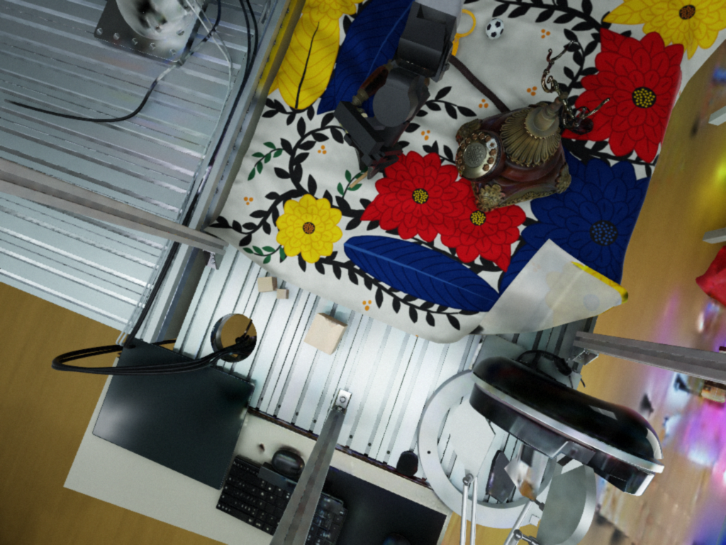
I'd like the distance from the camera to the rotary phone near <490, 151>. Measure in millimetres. 577 mm.
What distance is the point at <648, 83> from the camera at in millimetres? 668 mm.
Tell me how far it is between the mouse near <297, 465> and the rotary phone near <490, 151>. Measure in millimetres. 687 mm.
